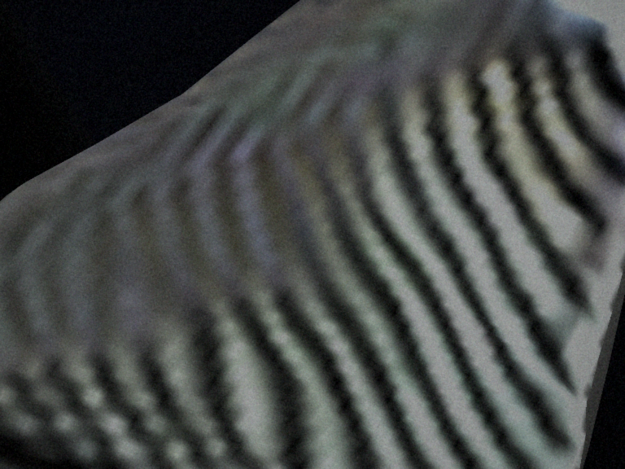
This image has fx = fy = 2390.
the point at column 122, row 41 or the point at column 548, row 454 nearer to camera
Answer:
The point at column 548, row 454.
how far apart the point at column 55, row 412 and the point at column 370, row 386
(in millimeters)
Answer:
72 mm.
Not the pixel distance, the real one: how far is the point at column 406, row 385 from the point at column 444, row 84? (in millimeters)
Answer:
89 mm.
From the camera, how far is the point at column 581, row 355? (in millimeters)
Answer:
576 mm.
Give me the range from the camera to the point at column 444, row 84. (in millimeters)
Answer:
603 mm.
